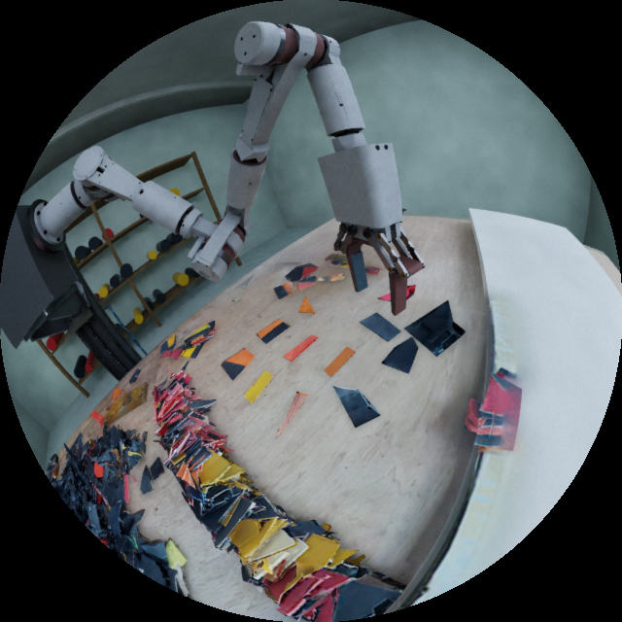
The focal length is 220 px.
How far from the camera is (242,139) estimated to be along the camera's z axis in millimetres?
199

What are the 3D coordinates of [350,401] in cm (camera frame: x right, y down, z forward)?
(4.6, 10.7, 23.6)

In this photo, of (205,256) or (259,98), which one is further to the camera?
(205,256)

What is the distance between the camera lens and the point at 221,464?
171 millimetres

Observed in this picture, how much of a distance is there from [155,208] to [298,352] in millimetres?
361

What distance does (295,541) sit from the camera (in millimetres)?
100

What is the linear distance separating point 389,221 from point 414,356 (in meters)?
0.174

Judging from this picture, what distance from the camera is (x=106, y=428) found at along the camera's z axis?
27.0cm

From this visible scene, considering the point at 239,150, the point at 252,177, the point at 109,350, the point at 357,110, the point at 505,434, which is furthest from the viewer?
the point at 109,350

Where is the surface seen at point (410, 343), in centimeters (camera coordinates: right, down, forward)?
(13.8, 4.5, 27.5)

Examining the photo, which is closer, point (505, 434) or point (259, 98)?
point (505, 434)

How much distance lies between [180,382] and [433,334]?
1.326 ft

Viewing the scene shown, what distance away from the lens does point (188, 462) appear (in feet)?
0.533

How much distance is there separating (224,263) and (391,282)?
11.08 inches

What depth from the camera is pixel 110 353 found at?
55.0 centimetres

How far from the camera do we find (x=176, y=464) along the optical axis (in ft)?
0.543

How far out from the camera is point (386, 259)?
20.7 centimetres
